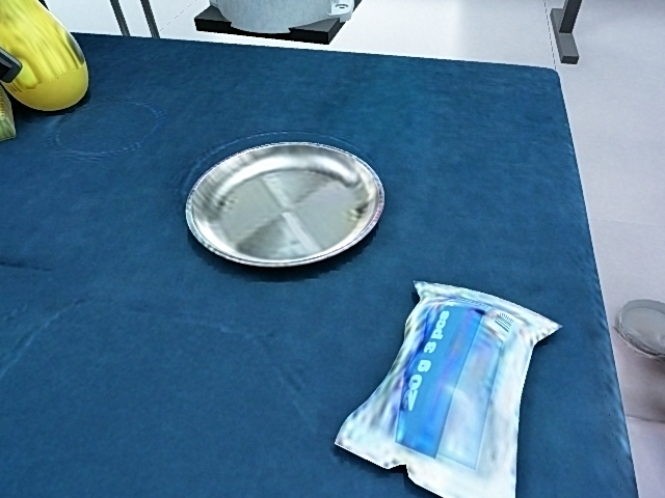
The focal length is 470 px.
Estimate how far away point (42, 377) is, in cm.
26.0
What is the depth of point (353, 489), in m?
0.220
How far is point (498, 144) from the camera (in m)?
0.408
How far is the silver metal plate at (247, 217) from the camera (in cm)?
33.5
